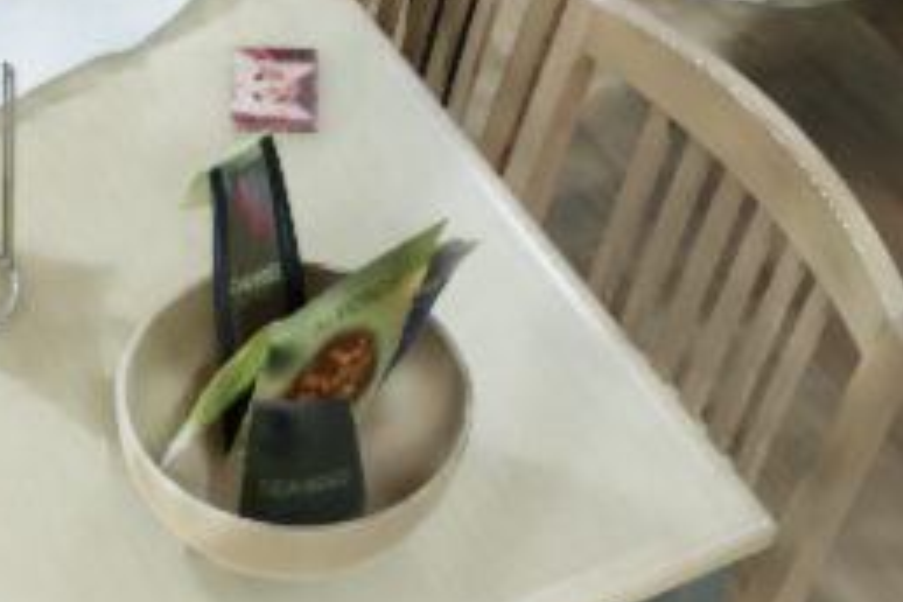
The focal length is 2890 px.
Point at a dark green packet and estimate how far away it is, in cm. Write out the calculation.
Pixel: (295, 488)
Edges: (245, 462), (359, 462)
Size in pixels = 359 - 245 = 114 px
Physical size ~ 8.3 cm
Depth = focal length * physical size / size in pixels = 2890 * 8.3 / 114 = 210.4 cm
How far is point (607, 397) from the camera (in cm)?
230.9
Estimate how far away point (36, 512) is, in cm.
222.9
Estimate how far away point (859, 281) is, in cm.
227.6
